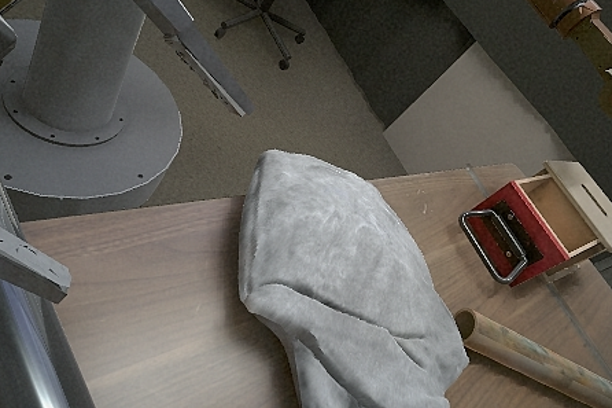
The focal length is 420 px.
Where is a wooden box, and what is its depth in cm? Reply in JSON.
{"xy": [587, 194], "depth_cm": 63.9}
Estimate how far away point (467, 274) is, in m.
0.527
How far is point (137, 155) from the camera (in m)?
1.003
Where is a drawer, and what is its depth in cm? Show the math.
Position in the image: (528, 214)
Endpoints: (501, 188), (551, 267)
Apparent span = √((551 − 501)² + (267 − 188)²) = 93 px
True span ≈ 11.4 cm
Depth = focal length × true span / apparent span = 420 × 11.4 / 93 = 51.5 cm
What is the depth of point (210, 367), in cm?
28.5
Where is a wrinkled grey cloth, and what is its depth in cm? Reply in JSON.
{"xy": [369, 377], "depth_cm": 29.9}
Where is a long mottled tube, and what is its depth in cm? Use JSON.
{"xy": [537, 361], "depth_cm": 44.4}
